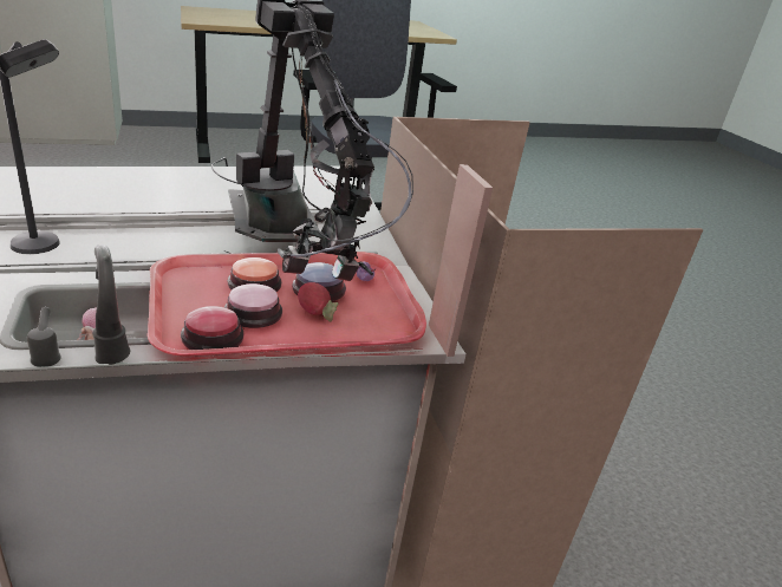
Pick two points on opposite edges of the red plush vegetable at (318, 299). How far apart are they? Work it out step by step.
Physical size ≈ 6.3 cm
Endpoints: (299, 292), (336, 307)
Apparent size = √((336 - 299)² + (307 - 292)²) = 40 px
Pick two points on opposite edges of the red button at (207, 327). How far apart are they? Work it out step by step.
Physical size ≈ 8.1 cm
Endpoints: (183, 327), (242, 327)
Apparent size = 242 - 183 = 59 px
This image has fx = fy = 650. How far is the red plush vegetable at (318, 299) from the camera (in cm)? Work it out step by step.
Depth = focal length · physical size / apparent size = 650 · 6.3 / 40 = 102.4 cm
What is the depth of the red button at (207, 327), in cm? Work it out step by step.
Depth = focal length · physical size / apparent size = 650 · 8.1 / 59 = 89.2 cm
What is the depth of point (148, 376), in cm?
90.8
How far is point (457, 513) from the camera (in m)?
1.160
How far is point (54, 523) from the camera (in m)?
1.025
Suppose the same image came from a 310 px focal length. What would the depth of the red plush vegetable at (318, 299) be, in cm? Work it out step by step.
Depth = focal length · physical size / apparent size = 310 · 6.3 / 40 = 48.8 cm
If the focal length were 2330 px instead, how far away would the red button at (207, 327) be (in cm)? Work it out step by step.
Depth = focal length · physical size / apparent size = 2330 · 8.1 / 59 = 319.9 cm
